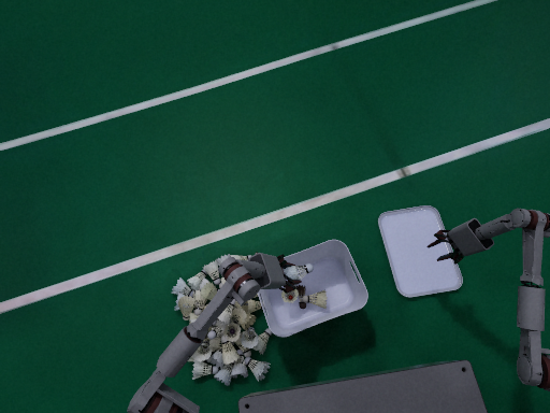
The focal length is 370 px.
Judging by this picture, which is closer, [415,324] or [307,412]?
[307,412]

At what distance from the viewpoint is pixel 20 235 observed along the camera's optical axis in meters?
1.521

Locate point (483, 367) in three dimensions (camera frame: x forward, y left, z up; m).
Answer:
(1.227, -0.692, -0.532)

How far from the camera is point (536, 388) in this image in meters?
1.193

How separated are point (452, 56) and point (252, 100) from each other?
3.216ft

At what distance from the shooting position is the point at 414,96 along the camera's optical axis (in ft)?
5.548

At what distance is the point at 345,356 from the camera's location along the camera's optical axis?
1.265 m

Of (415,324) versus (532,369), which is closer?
(532,369)

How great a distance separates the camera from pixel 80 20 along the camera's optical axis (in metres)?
2.026

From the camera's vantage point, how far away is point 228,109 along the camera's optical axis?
5.651ft

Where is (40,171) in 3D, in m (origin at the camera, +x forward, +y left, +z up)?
(1.642, 1.041, 0.155)

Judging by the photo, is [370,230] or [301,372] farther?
[370,230]

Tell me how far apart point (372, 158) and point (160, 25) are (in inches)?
52.69

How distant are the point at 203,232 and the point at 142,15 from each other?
1335 mm

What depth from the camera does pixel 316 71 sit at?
1.784m

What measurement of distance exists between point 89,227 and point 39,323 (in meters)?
0.392

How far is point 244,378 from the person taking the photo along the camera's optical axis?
1255 mm

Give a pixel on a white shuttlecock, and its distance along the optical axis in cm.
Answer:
(290,273), 105.4 cm
